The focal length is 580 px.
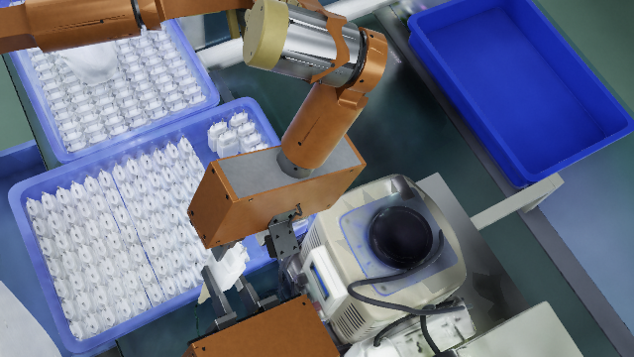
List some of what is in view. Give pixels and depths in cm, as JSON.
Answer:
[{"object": "blue tray", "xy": [493, 45], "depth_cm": 141.4}]

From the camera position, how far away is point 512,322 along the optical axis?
85.2 cm

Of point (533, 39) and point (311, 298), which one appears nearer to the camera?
point (311, 298)

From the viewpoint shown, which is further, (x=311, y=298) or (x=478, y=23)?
(x=478, y=23)

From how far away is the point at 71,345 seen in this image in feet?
2.989

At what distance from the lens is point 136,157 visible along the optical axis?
1.111 m

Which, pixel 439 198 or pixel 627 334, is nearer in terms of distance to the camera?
pixel 439 198

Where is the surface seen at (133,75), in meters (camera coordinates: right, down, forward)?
(-0.362, -0.202, 1.132)

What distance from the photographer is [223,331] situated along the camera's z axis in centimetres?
62.2

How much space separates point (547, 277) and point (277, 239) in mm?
803

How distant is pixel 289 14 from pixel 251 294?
0.381 m

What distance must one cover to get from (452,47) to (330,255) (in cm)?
77.0

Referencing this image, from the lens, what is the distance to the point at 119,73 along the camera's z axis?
114.2cm

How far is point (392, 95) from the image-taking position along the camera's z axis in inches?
51.84

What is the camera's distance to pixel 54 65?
1163mm

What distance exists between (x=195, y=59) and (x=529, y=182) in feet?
2.395

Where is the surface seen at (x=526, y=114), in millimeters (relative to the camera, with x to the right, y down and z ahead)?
(486, -148, 1333)

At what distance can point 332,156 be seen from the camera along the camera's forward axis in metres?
0.553
